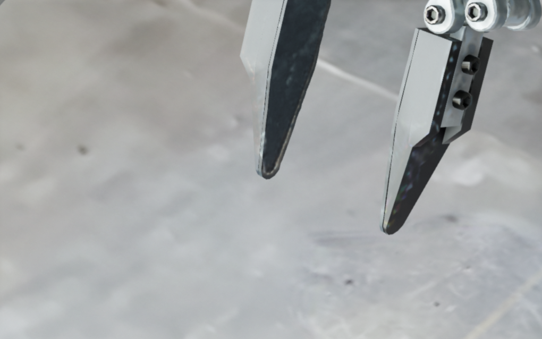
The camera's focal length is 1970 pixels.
From this vantage point, how far off is pixel column 413, row 41? (in centimeters) Just the number.
Answer:
53.0
What depth does the camera see pixel column 473, row 10 at? (in centimeters) Just the number.
Answer:
51.4
So is pixel column 418, row 181 further from the camera than 39 cm, would you say? (Y/N)
Answer:
Y.
